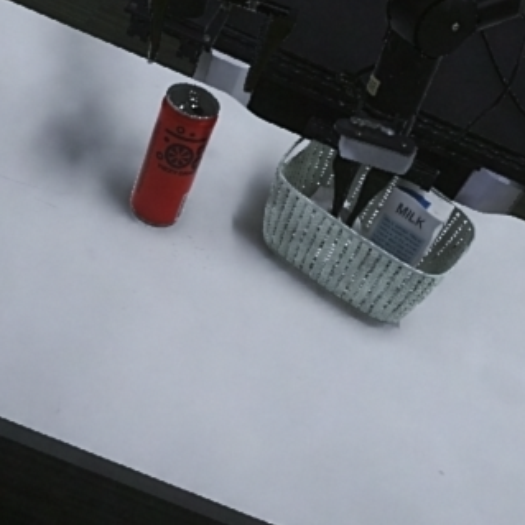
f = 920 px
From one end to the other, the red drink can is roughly 15.1 centimeters.
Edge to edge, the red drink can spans 5.7 centimeters.
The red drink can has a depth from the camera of 87.7 centimeters.
